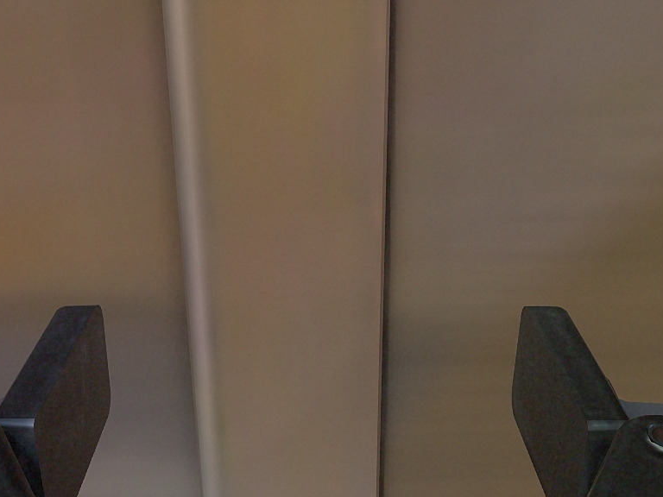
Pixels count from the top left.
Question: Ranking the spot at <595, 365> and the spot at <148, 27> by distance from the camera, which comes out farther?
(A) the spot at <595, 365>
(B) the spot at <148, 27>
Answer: B

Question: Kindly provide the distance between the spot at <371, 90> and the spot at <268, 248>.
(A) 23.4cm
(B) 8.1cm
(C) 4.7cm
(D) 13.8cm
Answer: C

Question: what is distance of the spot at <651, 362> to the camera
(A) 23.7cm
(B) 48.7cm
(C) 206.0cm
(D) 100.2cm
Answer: A

